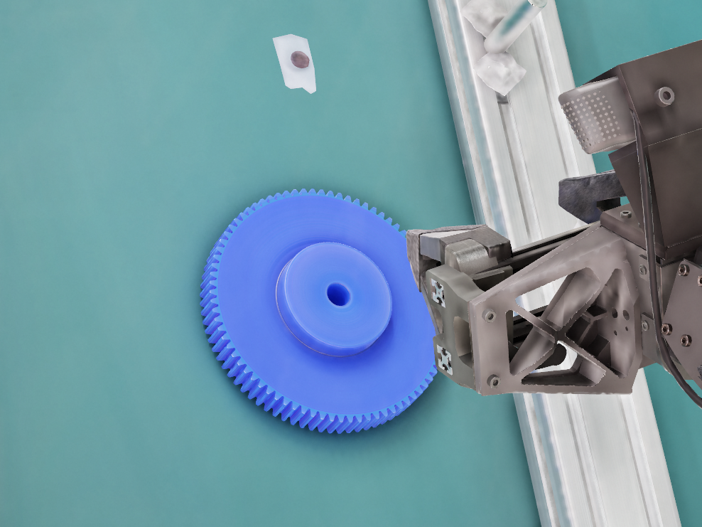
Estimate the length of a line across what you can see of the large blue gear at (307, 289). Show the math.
Physical span ≈ 12.4 cm
Edges: (279, 193), (349, 433)
Span in pixels = √((349 - 279)² + (433 - 193)²) = 250 px
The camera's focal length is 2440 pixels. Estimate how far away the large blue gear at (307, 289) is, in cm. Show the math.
Depth = focal length · physical span / span in pixels = 2440 · 12.4 / 250 = 121.0 cm
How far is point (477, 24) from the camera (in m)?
1.265
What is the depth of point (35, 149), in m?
1.160
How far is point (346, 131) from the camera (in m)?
1.241
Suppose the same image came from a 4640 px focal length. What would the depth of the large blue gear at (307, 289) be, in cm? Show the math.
Depth = focal length · physical span / span in pixels = 4640 · 12.4 / 250 = 230.1 cm
